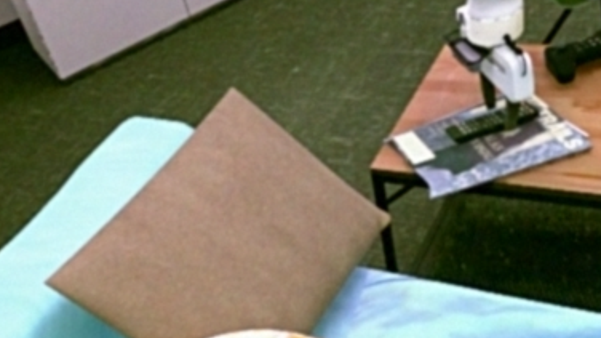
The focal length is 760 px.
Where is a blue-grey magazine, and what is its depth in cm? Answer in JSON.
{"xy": [528, 148], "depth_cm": 133.9}
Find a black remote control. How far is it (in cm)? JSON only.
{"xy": [457, 136], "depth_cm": 138.8}
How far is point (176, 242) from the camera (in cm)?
102.6
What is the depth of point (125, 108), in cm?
285.9
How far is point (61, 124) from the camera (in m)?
2.905
